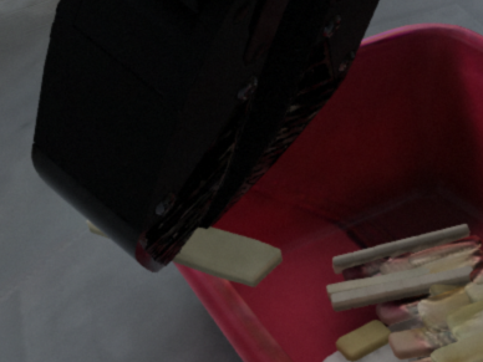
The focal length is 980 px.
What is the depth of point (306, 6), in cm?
17.7
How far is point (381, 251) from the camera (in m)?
0.319
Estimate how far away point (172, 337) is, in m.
0.330
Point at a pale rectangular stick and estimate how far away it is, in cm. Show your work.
Location: (334, 286)
Edges: (327, 293), (421, 267)
Size in the image = √((421 - 327)² + (293 - 267)²) = 98 px
Real size ≈ 3.1 cm
Distance = focal length × real size / size in the image = 980 × 3.1 / 98 = 31.0 cm
